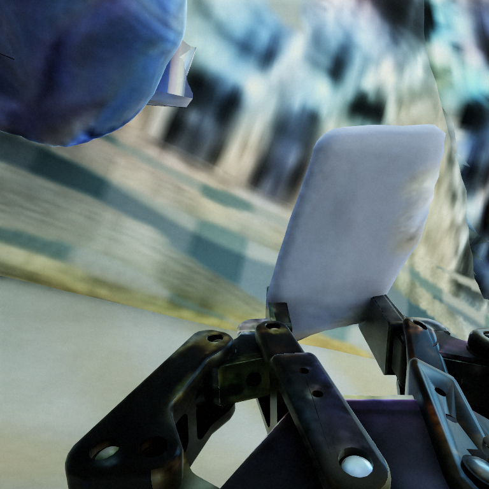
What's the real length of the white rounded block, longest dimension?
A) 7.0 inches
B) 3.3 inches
B
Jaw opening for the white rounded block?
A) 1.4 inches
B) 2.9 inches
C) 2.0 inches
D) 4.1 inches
C
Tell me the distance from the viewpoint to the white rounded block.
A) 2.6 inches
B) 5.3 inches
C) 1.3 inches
B
